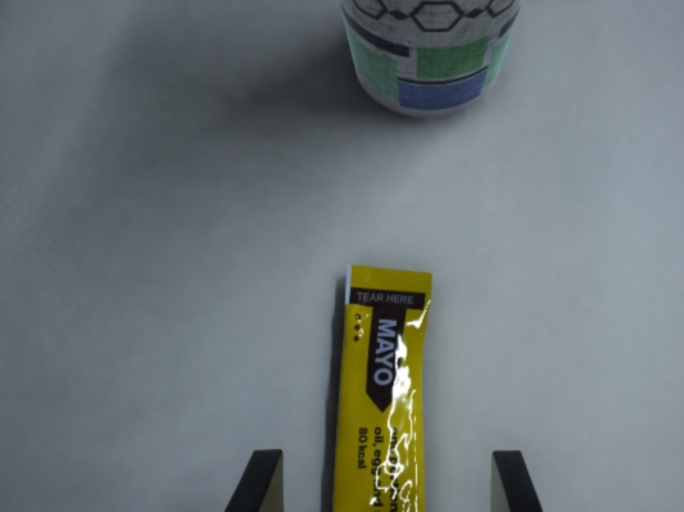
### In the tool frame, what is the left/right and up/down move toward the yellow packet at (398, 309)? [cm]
Move 0.1cm right and 2.9cm up to align with the yellow packet.

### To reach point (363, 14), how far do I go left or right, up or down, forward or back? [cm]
The fingertips need to go 1.0cm left, 12.7cm up and 8.2cm forward.

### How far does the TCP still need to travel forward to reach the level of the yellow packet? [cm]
Estimated 6.6cm.

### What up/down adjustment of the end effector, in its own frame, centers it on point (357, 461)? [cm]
The up/down move of the end effector in its own frame that lines it up with point (357, 461) is 1.0cm down.

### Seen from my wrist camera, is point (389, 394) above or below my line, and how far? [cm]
Should be 0.6cm up.

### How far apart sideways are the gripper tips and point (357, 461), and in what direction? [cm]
Estimate: 1.0cm left.

